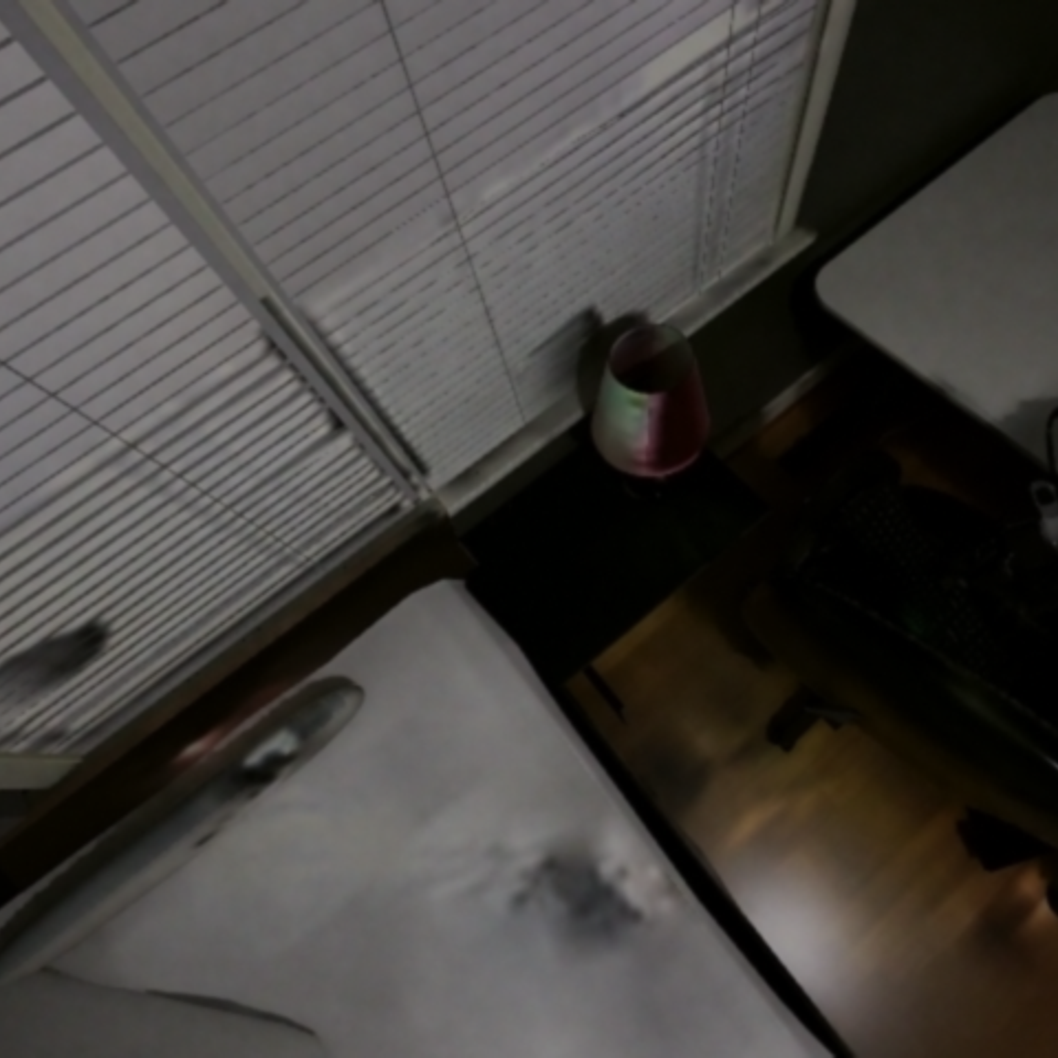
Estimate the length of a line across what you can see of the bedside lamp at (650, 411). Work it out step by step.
Physical size ≈ 18.2 cm
Edge pixels: (597, 398), (709, 427)
Size in pixels = √((709 − 597)² + (427 − 398)²) = 116 px
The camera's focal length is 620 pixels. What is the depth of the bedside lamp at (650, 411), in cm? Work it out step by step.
Depth = focal length × physical size ÷ size in pixels = 620 × 18.2 ÷ 116 = 97.3 cm
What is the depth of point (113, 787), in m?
0.918
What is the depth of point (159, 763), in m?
0.953
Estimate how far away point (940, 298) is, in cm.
118.6
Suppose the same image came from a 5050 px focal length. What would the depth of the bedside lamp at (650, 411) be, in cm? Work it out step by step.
Depth = focal length × physical size ÷ size in pixels = 5050 × 18.2 ÷ 116 = 792.3 cm
